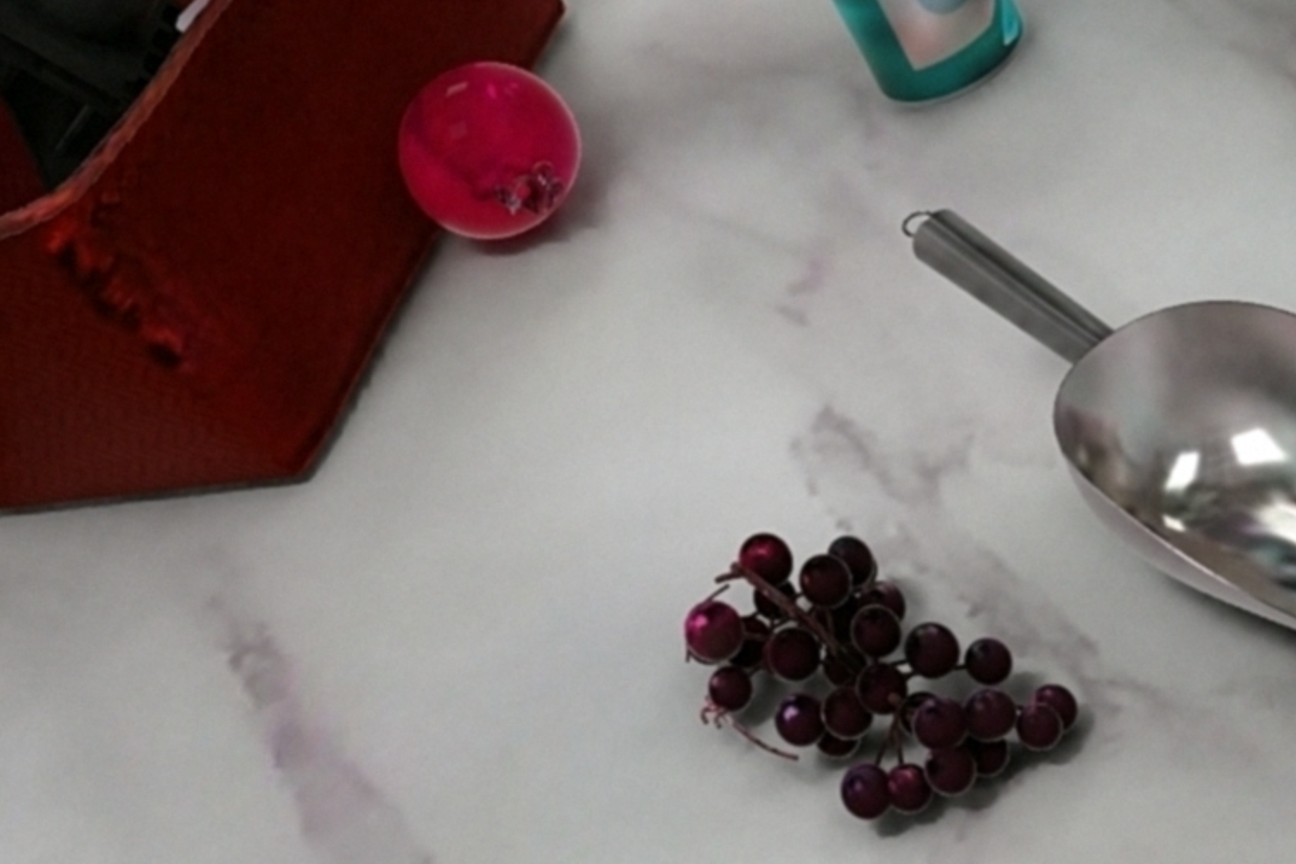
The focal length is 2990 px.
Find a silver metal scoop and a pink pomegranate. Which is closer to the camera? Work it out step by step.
Silver metal scoop: at (1168, 438), depth ≈ 99.2 cm
Pink pomegranate: at (508, 120), depth ≈ 129.6 cm
Depths: 99.2 < 129.6
Answer: silver metal scoop
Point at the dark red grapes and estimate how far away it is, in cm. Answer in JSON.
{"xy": [821, 586], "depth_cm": 98.1}
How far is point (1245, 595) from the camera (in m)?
0.888
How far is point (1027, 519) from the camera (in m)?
1.026
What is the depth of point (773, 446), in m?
1.128
